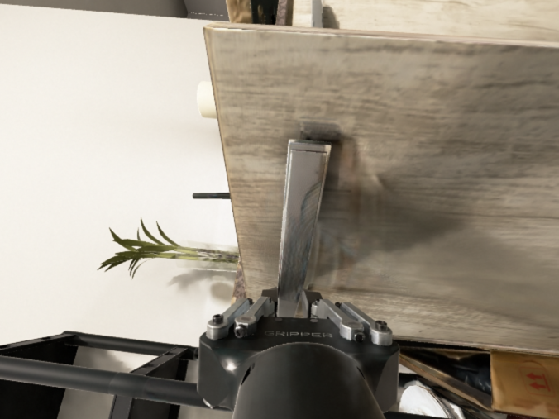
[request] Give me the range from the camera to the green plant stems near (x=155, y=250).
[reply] 61.9 cm
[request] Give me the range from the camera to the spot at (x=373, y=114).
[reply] 12.2 cm
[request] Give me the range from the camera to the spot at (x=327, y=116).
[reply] 12.5 cm
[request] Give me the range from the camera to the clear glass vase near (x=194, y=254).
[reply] 61.1 cm
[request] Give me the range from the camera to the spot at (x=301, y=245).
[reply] 16.2 cm
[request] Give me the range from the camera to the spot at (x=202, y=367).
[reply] 10.2 cm
